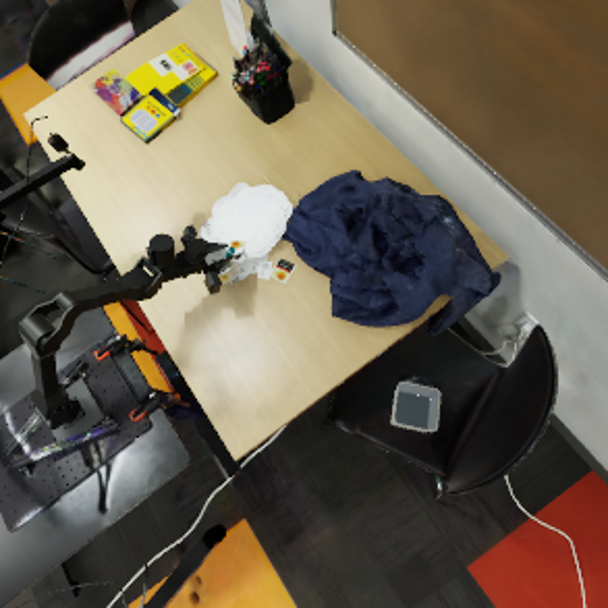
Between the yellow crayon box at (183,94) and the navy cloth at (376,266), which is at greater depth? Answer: yellow crayon box
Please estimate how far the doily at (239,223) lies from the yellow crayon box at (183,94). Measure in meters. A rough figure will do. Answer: 0.6
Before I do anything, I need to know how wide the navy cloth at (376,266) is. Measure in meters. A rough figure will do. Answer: 0.4
